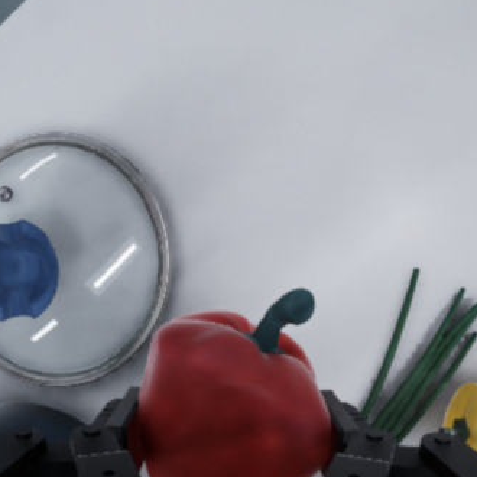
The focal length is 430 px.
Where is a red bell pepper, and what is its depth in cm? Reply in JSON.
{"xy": [217, 405], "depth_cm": 11.1}
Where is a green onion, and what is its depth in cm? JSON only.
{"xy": [385, 419], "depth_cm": 26.8}
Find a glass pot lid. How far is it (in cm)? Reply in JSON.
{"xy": [57, 210], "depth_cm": 24.9}
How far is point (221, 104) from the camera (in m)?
0.261
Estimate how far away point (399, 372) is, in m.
0.279
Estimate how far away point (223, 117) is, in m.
0.262
